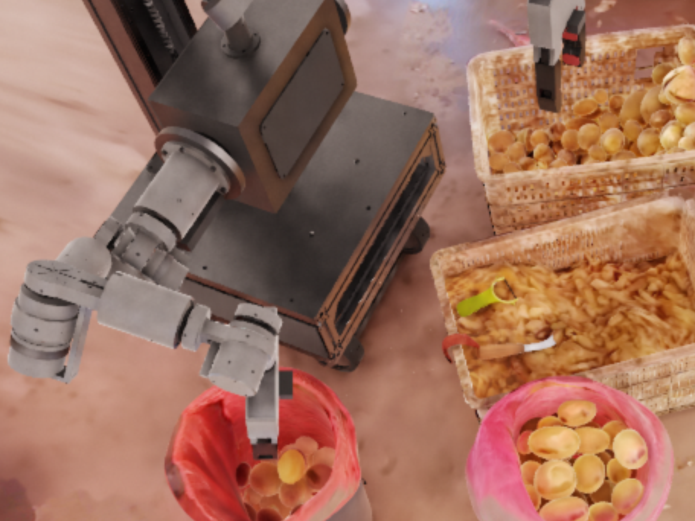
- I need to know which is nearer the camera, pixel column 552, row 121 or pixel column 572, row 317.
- I'd say pixel column 572, row 317.
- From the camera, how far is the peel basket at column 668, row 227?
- 7.4 ft.
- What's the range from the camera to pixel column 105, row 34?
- The depth is 6.5 ft.
